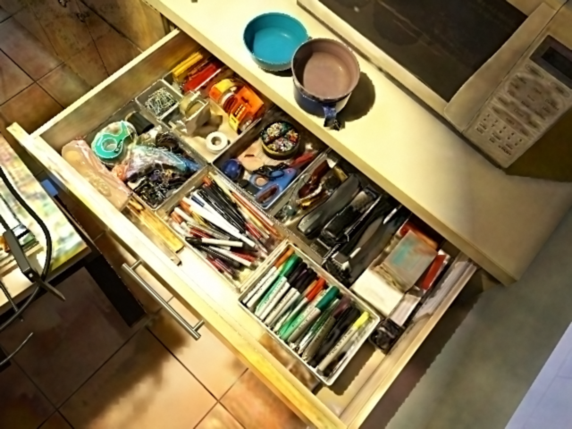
1. What distance is the tape dispenser at 105,149 from the camera at? I need it in cm. Format: JSON
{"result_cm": 94.0}
2. Depth estimate for the dark stapler at 308,222, please. I need it in cm. Format: JSON
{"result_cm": 92.9}
3. What's the distance from my viewpoint to the open wooden drawer at 221,312? I need it in cm. Format: JSON
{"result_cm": 74.9}
4. between pixel 167,361 and pixel 501,397 which is further from camera
Format: JSON
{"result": "pixel 167,361"}
5. Compute the depth of pixel 79,307 in camera coordinates. I need it in cm. Format: JSON
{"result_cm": 157.4}
